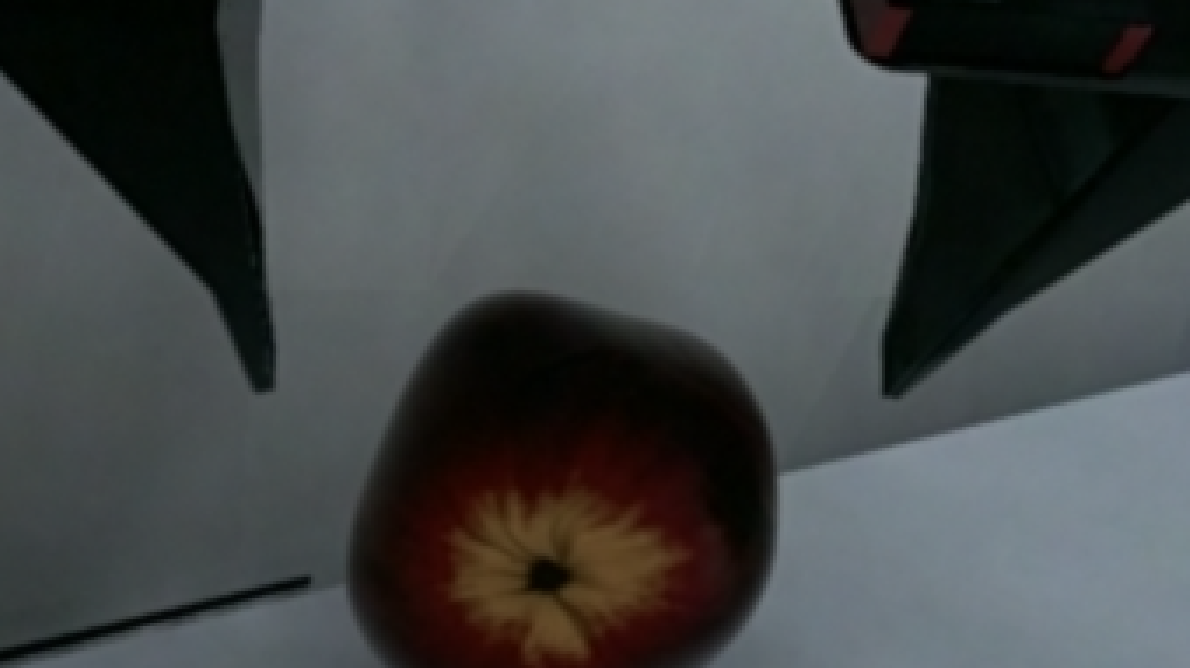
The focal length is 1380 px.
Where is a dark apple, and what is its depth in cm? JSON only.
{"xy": [530, 554], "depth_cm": 19.5}
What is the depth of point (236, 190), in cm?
15.1
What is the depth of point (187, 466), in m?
0.299
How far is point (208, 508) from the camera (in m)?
0.304
